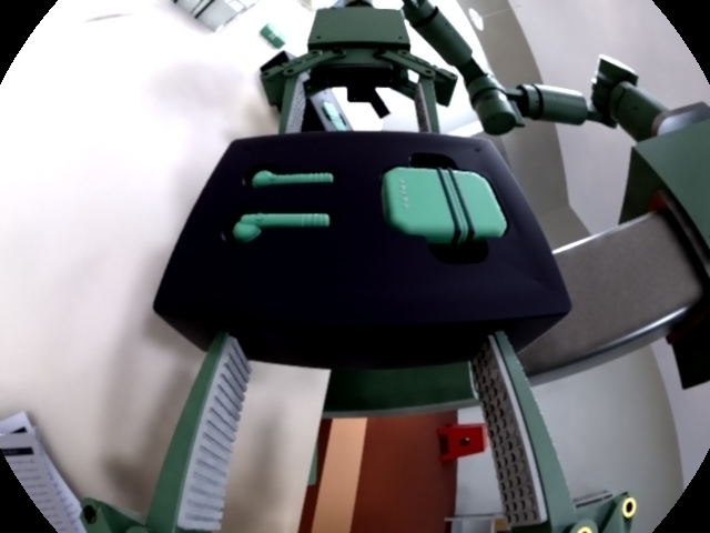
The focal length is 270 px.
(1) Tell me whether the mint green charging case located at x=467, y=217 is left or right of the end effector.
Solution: Right
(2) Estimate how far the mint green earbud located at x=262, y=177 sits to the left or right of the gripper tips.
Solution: 4.7 cm left
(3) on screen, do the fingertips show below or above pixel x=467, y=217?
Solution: Below
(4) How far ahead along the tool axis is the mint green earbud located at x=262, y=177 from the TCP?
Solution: 5.2 cm
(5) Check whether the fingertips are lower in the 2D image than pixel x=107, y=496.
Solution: No
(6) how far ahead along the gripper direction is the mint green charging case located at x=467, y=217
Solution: 2.5 cm
